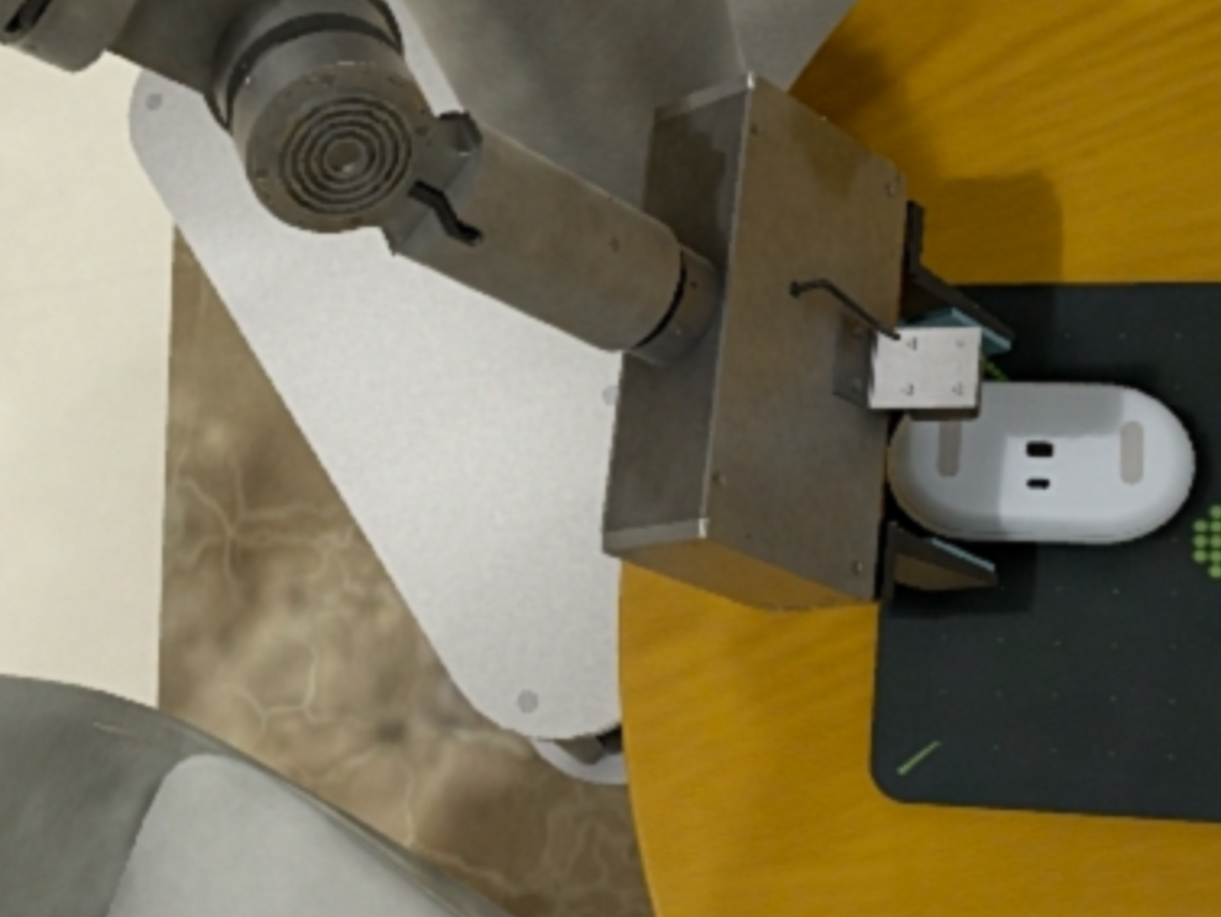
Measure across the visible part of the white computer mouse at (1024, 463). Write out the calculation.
Actual span ≈ 10.8 cm
Edge pixels: (888, 463), (1194, 463)
Apparent span = 1194 − 888 = 306 px
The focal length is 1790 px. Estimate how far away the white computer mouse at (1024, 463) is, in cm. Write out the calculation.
Depth = focal length × actual span ÷ apparent span = 1790 × 10.8 ÷ 306 = 63.2 cm
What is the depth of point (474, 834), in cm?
146.8
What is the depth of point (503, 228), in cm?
48.5
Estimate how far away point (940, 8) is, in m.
0.73
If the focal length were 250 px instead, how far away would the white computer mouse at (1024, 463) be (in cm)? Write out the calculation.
Depth = focal length × actual span ÷ apparent span = 250 × 10.8 ÷ 306 = 8.8 cm
